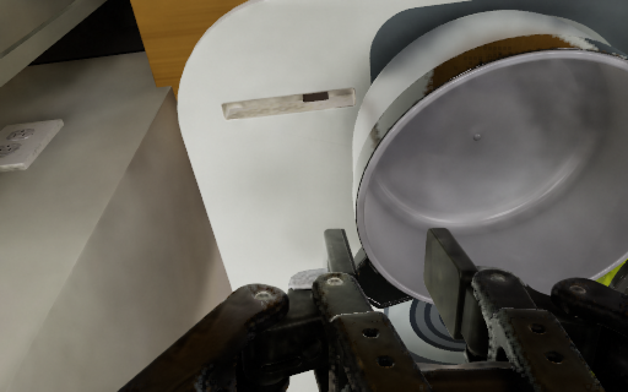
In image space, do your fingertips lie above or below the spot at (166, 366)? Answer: Above.
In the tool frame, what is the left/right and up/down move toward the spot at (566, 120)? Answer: Right 0.097 metres, then up 0.034 metres.
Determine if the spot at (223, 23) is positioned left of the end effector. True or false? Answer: True.
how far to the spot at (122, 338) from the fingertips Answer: Around 0.435 metres.
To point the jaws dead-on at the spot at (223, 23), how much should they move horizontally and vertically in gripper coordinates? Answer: Left 0.060 metres, then up 0.077 metres.
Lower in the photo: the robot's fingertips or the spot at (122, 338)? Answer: The spot at (122, 338).
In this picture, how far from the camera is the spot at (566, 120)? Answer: Around 0.230 metres.
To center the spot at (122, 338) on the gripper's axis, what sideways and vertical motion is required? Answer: Left 0.215 metres, then down 0.233 metres.
